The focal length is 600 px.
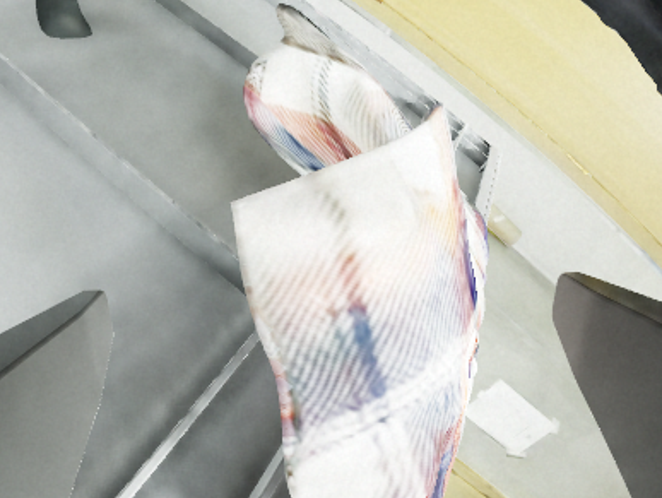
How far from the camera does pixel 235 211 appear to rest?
0.386ft

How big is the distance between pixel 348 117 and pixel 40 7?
0.185 m

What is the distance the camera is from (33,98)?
0.226m

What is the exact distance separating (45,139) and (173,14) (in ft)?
0.639

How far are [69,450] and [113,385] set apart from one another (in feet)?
0.288

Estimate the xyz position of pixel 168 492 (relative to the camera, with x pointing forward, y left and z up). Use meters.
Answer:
(0.156, 0.045, -0.069)

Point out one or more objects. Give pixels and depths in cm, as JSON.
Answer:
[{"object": "plaid shirt", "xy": [353, 303], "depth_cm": 12.4}]

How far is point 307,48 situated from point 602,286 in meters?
0.194

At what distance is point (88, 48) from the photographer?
289 mm

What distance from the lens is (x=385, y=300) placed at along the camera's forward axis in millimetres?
127

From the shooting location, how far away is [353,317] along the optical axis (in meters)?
0.125

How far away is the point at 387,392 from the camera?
13.0cm

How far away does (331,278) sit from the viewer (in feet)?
0.397

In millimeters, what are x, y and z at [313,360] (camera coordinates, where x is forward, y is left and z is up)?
(125, 3, -23)

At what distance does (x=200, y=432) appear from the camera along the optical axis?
0.177 meters
